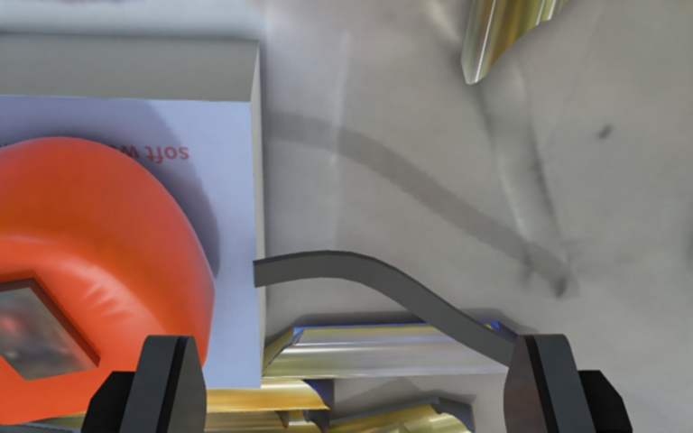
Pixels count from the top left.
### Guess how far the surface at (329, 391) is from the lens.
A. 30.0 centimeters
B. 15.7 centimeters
A

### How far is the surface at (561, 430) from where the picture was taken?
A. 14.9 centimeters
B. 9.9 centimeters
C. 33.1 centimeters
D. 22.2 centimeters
B

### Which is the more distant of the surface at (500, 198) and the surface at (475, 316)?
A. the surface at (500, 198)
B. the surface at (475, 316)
B

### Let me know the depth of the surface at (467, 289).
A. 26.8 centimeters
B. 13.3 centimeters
A

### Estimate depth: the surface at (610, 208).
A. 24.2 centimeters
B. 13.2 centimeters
A

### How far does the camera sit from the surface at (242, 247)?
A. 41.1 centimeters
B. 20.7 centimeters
B

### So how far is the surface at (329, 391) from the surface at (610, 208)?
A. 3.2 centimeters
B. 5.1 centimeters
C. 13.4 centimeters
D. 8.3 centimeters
C

